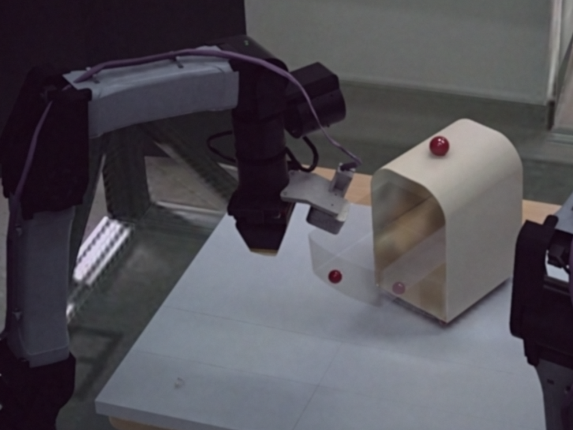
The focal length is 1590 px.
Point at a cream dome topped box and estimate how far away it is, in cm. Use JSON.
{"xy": [453, 236], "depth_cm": 194.3}
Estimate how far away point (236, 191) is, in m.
1.818
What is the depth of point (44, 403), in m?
1.739
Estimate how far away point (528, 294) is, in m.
1.391
